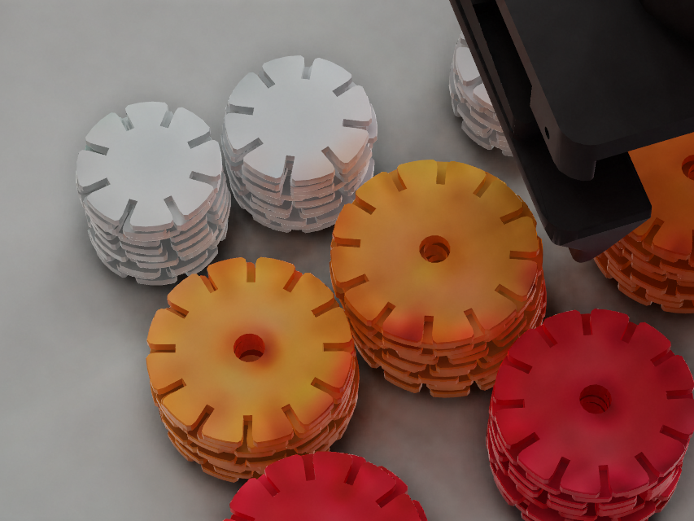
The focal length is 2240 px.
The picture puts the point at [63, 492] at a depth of 49 centimeters.
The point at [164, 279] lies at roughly 51 centimeters from the camera.
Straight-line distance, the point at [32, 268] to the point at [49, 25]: 7 centimeters.
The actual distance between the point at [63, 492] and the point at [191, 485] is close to 3 centimeters.
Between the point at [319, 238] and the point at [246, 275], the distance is 4 centimeters.
